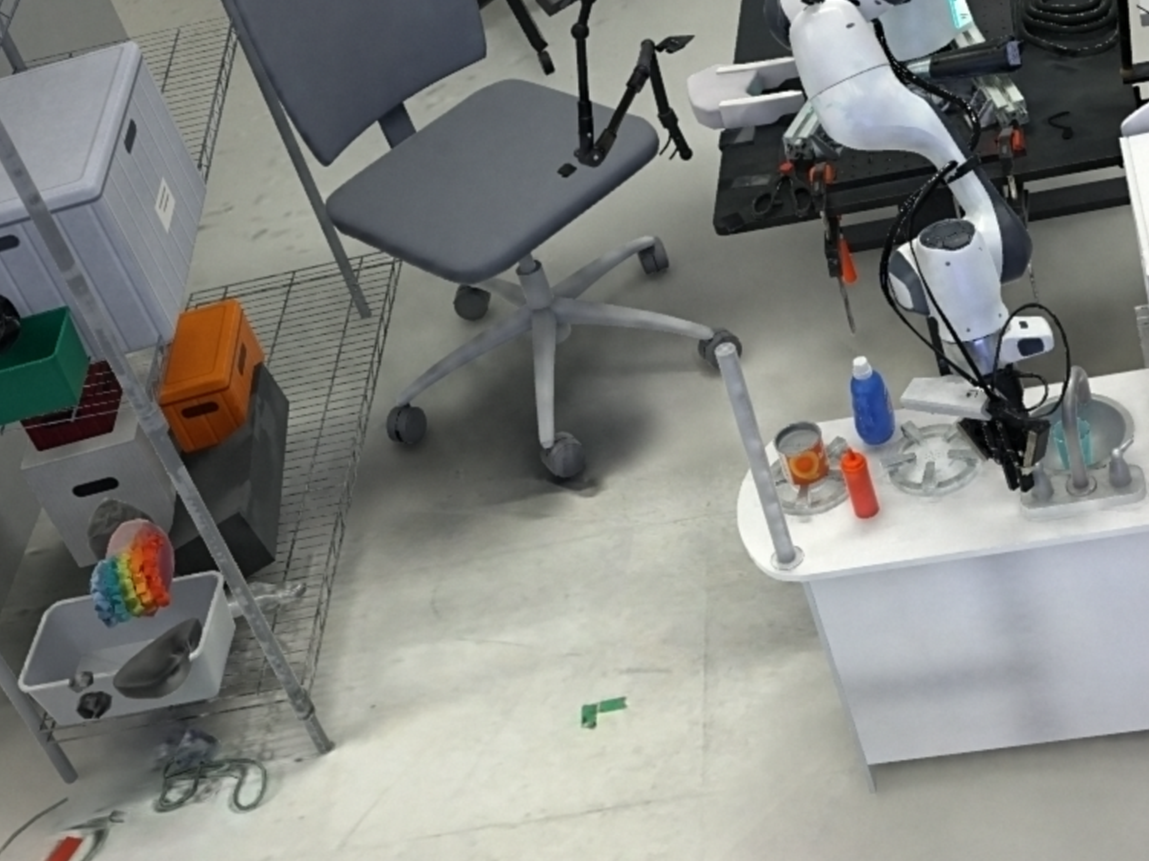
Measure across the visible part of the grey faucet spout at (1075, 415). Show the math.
Actual size ≈ 15.4 cm
Endpoints: (1073, 484), (1077, 367)
Size in the image = √((1077 - 1073)² + (484 - 367)²) = 117 px
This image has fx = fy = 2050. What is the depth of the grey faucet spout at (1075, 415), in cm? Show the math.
Depth = focal length × actual size / size in the image = 2050 × 15.4 / 117 = 269.8 cm
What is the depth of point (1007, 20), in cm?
308.4
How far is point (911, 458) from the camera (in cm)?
273.1
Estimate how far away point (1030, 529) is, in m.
2.600
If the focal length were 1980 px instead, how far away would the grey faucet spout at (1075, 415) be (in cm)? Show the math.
Depth = focal length × actual size / size in the image = 1980 × 15.4 / 117 = 260.6 cm
